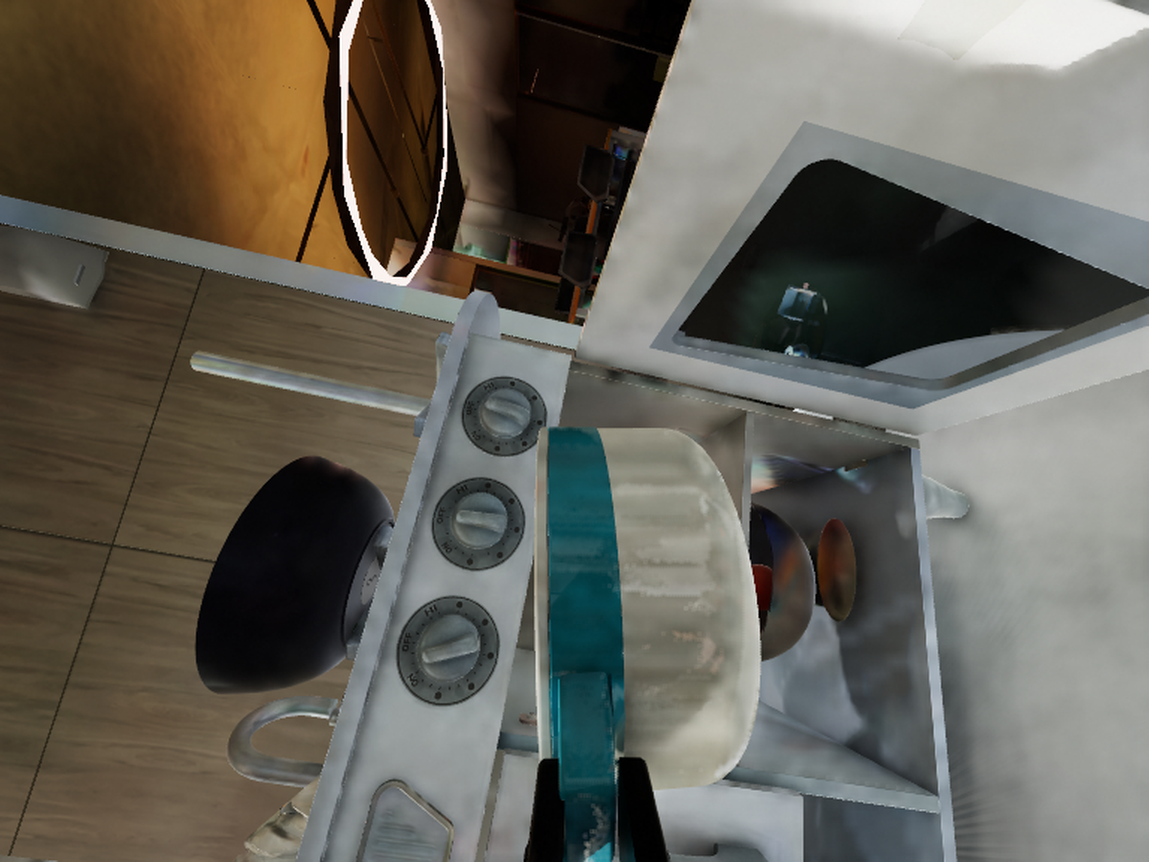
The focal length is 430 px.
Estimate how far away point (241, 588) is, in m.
0.253
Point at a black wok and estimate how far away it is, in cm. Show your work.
Position in the image: (305, 524)
Opposite edges: (220, 551), (361, 617)
Size in the image = √((361 - 220)² + (617 - 551)²) = 156 px
Physical size ≈ 10.7 cm
Distance = focal length · physical size / size in the image = 430 · 10.7 / 156 = 29.5 cm
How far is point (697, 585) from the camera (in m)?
0.111
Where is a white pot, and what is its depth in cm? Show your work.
Position in the image: (665, 687)
Opposite edges: (535, 644), (759, 644)
Size in the image = 759 - 535 = 224 px
Physical size ≈ 5.7 cm
Distance = focal length · physical size / size in the image = 430 · 5.7 / 224 = 10.9 cm
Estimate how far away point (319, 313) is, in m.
1.633
